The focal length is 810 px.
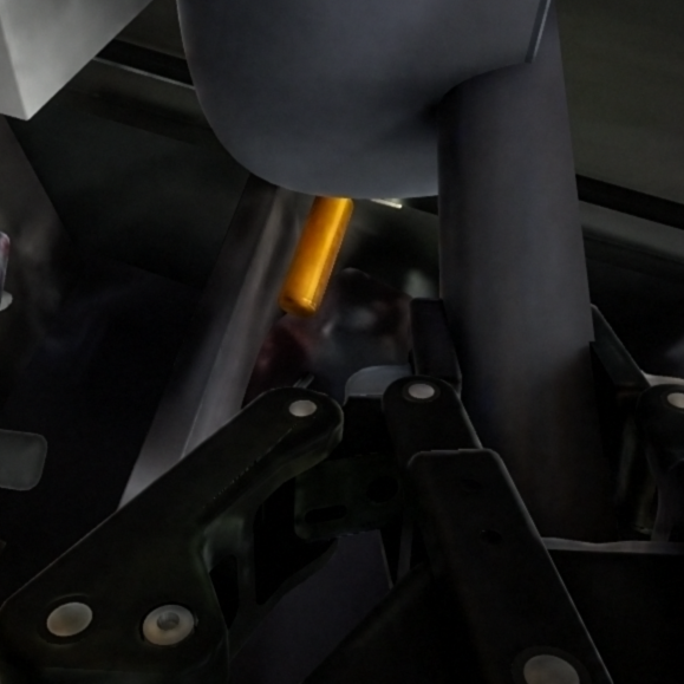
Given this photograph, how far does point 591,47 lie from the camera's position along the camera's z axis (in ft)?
2.149

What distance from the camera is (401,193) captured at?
0.761ft

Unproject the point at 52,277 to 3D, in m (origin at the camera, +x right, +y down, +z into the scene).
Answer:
(-0.365, -0.082, 1.014)

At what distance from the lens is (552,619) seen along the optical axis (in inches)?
3.07

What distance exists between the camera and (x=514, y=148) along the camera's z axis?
169 millimetres

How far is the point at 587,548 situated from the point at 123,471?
36.89 inches

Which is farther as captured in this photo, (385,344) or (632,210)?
(385,344)

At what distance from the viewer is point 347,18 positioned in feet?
0.546

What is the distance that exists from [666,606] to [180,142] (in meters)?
0.759

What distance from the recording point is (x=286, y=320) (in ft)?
2.437

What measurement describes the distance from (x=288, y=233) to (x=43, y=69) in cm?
50.3

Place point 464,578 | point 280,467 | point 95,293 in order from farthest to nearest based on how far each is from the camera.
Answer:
point 95,293, point 280,467, point 464,578

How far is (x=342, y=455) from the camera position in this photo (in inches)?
4.70

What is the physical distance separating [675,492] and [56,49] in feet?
0.671

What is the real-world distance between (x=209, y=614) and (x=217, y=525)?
0.016m

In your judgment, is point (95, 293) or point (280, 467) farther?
point (95, 293)

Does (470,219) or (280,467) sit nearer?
(280,467)

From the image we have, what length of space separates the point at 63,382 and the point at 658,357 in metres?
0.708

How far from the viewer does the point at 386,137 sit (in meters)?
0.196

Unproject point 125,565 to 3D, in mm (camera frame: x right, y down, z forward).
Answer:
(-24, 25, 89)

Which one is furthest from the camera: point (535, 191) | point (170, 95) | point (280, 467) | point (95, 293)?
point (95, 293)

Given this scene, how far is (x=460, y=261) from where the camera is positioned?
0.161 metres

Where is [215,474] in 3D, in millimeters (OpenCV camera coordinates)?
(-16, 17, 105)
